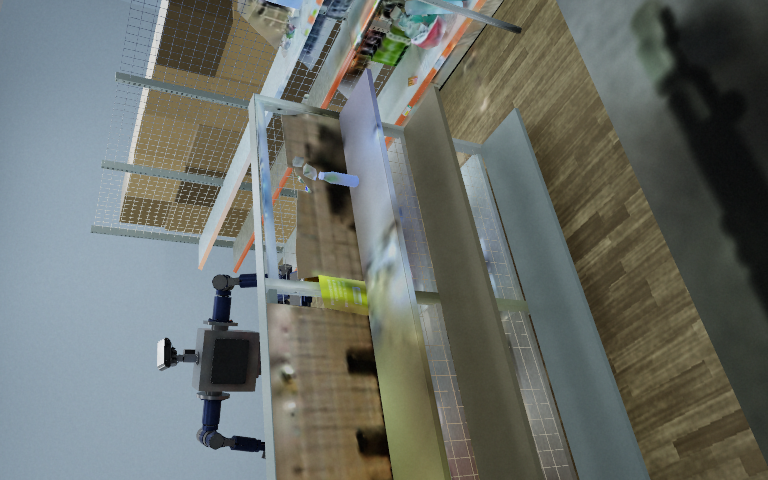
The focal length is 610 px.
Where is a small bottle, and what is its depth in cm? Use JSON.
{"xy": [353, 179], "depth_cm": 250.3}
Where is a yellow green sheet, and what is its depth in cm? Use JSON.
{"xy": [335, 293], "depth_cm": 224.7}
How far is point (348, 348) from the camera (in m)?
2.198
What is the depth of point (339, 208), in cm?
253.1
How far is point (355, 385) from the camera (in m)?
2.132
